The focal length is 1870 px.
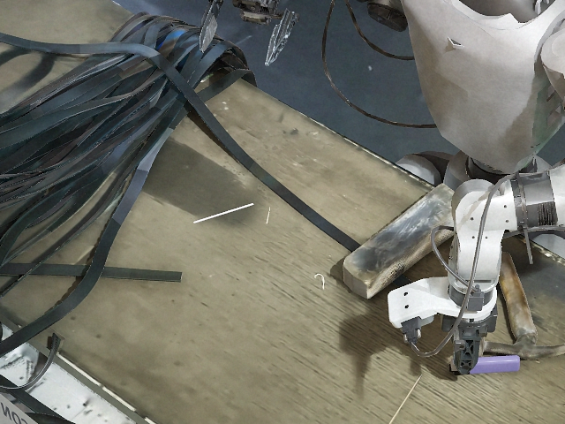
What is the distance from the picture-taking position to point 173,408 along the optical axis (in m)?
2.20

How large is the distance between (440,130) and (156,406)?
1.775 feet

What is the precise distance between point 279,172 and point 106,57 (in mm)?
323

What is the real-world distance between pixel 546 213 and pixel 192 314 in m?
0.50

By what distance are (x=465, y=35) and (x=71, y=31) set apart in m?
0.69

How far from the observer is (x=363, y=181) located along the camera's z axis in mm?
2432

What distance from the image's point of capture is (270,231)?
2381mm

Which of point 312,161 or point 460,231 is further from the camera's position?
point 312,161

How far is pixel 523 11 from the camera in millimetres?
2177

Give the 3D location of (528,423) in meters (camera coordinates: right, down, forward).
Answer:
(0.284, 0.244, 2.157)

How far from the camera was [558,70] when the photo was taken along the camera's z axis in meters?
2.13

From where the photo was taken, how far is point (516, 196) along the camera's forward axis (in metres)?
2.01

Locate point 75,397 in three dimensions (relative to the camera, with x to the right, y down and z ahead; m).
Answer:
(-0.249, 0.223, 2.244)

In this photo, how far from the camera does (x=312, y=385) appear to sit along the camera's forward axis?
7.254 ft

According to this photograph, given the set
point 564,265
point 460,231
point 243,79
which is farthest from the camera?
point 243,79

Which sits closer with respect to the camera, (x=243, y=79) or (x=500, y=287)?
(x=500, y=287)

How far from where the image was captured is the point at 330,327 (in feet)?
7.45
